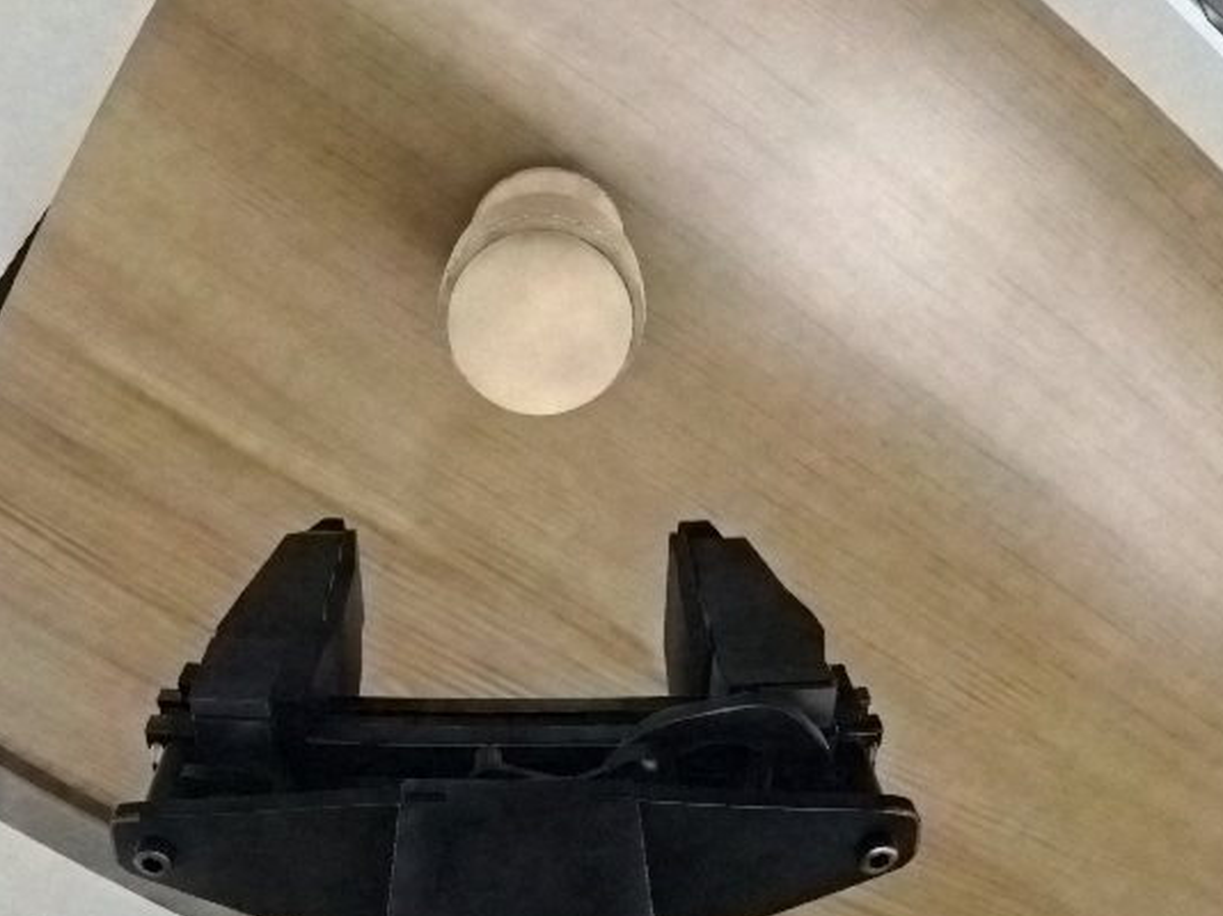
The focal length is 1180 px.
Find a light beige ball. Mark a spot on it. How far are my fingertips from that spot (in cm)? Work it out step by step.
Where the fingertips would meet: pixel (513, 575), depth ≈ 19.6 cm
Light beige ball: pixel (537, 321), depth ≈ 24.2 cm
Ahead = object depth − fingertip depth = 24.2 − 19.6 = 4.6 cm
Right of the fingertips ≈ 0.5 cm
Down from the fingertips ≈ -4.3 cm
Total distance = √(ahead² + right² + down²) = √(4.6² + 0.5² + (-4.3)²) = 6.3 cm
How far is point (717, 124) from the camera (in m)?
0.302
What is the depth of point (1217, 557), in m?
0.346
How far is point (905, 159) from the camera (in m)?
0.302
